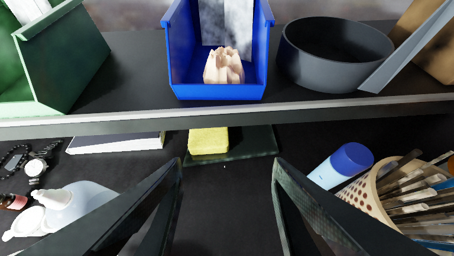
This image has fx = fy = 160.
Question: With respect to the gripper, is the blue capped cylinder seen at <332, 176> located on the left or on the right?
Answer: Right, no doubt.

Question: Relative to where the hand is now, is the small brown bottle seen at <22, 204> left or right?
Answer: From what I can see, left.

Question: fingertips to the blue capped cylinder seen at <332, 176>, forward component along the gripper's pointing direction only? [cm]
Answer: Close to 8.3 centimetres.

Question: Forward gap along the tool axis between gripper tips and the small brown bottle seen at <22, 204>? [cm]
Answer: Around 10.2 centimetres to go.

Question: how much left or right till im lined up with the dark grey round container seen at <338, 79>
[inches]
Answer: Maybe 5.4 inches to the right.

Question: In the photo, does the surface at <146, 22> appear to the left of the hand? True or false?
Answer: True

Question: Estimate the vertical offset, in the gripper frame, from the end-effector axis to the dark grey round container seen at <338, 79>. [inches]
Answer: It's 0.8 inches up in the gripper's frame.

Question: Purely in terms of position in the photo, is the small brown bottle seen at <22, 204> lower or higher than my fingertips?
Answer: The small brown bottle seen at <22, 204> is lower in the photo.

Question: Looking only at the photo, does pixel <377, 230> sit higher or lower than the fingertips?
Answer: In the photo, pixel <377, 230> appears lower than the fingertips.

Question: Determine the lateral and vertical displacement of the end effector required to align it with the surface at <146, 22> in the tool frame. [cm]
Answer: It's 16.6 centimetres to the left and 8.8 centimetres up in the gripper's frame.

